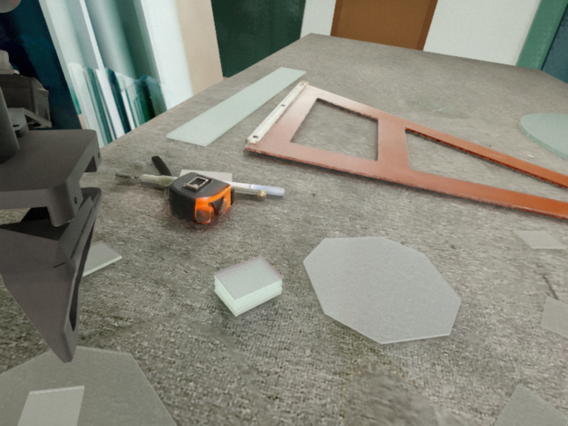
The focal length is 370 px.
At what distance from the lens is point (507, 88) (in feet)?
4.45

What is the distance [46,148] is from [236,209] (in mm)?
315

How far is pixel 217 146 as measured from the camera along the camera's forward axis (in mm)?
609

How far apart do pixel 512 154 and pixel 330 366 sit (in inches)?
26.48

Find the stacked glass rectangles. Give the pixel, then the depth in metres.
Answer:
(259, 271), 0.336 metres

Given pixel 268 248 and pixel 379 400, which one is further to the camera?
pixel 268 248

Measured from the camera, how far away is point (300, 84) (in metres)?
0.95

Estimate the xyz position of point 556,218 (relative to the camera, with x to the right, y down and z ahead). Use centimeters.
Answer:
(39.7, 0.8, 53.6)

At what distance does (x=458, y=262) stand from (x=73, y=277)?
0.40m

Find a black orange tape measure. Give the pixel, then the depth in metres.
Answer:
(191, 196), 0.401 metres

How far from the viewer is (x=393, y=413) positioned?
25.8 cm

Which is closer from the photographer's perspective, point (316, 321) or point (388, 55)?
point (316, 321)

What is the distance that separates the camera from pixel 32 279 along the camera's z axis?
12.1cm

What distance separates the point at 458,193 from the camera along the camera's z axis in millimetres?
545

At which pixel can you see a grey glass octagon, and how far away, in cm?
(363, 283), 36.3 cm

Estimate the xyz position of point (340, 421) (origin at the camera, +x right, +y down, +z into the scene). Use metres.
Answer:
(0.038, 0.141, 0.249)

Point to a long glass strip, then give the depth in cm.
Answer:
[205, 127], 65.7 cm

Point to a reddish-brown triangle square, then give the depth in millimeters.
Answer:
(390, 130), 750 millimeters

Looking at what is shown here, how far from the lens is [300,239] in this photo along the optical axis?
1.370 feet

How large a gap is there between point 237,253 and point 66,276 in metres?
0.26

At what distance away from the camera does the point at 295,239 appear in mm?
416

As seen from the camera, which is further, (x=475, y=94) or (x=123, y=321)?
(x=475, y=94)
